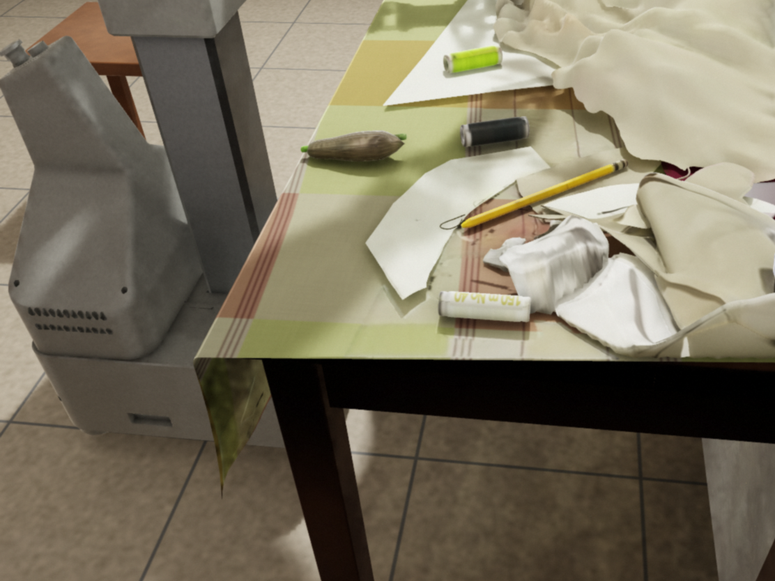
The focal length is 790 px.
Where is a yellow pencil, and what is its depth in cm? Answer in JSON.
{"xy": [566, 185], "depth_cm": 70.1}
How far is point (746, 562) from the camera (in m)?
1.09
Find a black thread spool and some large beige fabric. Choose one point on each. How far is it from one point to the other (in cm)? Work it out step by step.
Black thread spool: at (510, 127), depth ≈ 76.1 cm
Large beige fabric: at (672, 56), depth ≈ 80.0 cm
Gap in the image plane ≈ 18.7 cm
Depth gap = 80.0 - 76.1 = 3.9 cm
Total distance = √(gap in the image plane² + depth gap²) = √(18.7² + 3.9²) = 19.1 cm
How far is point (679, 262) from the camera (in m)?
0.58
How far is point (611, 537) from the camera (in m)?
1.30
